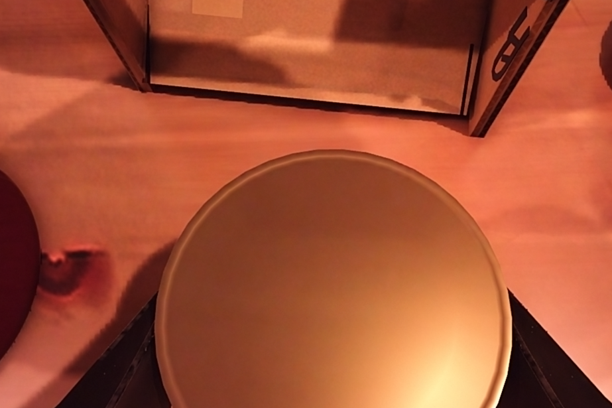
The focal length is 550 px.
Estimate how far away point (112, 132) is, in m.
0.231
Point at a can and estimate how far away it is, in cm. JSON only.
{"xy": [396, 311], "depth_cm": 10.5}
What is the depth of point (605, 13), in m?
0.252
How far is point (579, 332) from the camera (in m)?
0.206
